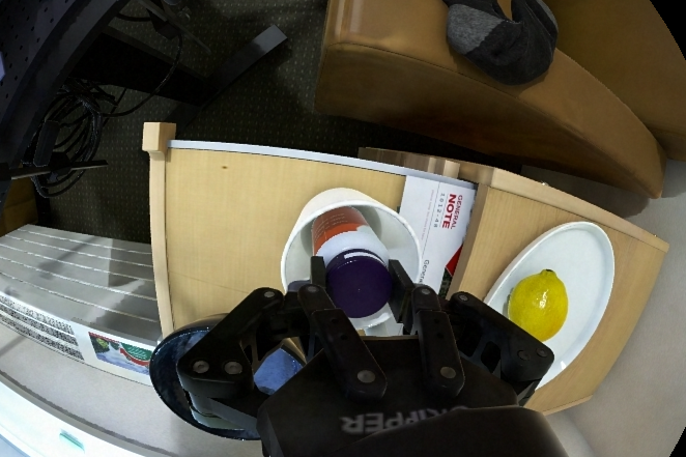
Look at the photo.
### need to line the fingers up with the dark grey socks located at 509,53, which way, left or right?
Right.

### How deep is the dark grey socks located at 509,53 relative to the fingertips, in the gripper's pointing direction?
Around 6.1cm to go.

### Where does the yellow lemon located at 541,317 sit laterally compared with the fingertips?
Approximately 18.6cm right.

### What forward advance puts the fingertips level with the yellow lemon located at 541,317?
Roughly 0.6cm.

